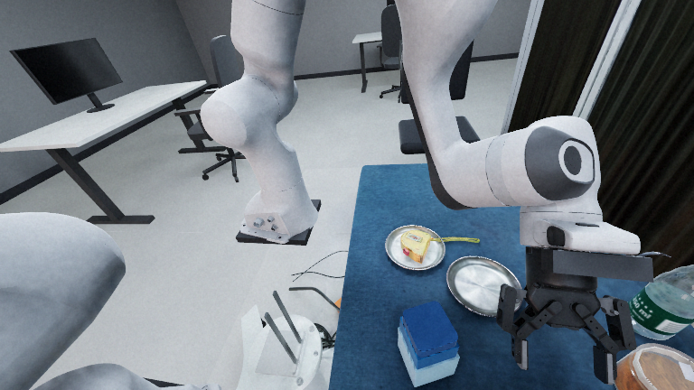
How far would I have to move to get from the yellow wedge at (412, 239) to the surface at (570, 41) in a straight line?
My estimate is 82.9 centimetres.
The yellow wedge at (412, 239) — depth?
Close to 59.6 centimetres.
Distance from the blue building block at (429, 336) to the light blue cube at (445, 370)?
I'd say 9.6 centimetres.
